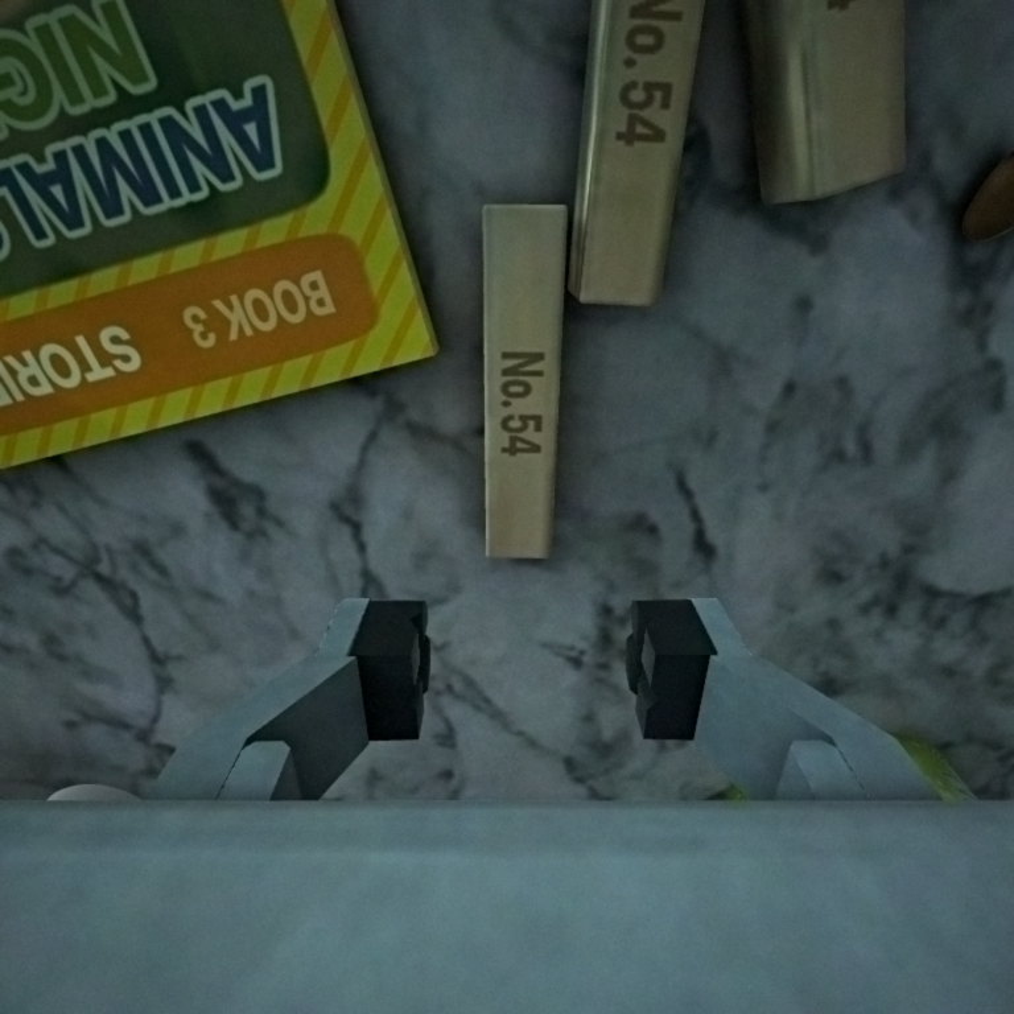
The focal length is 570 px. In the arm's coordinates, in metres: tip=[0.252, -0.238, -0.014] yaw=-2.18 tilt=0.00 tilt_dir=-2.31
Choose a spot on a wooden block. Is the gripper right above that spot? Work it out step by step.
Wooden block: pixel (510, 436)
Where the gripper would land: (523, 547)
Gap right in the picture: about -0.003 m
Gap up in the picture: about 0.027 m
Picture right, in the arm's axes = (cos(yaw), sin(yaw)) = (cos(-2.18), sin(-2.18)) = (-0.572, -0.820)
Picture up, in the arm's axes = (-sin(yaw), cos(yaw)) = (0.820, -0.572)
Move = gap right * picture right + gap up * picture up = -0.003 * (-0.572, -0.820) + 0.027 * (0.820, -0.572) = (0.024, -0.013) m
Target = tip + move = (0.252, -0.238) + (0.024, -0.013) = (0.276, -0.251) m
Distance to move = sqrt(0.024^2 + (-0.013)^2) = 0.027 m
Lined up (within 0.02 m)? 0.027 >= 0.02, so no
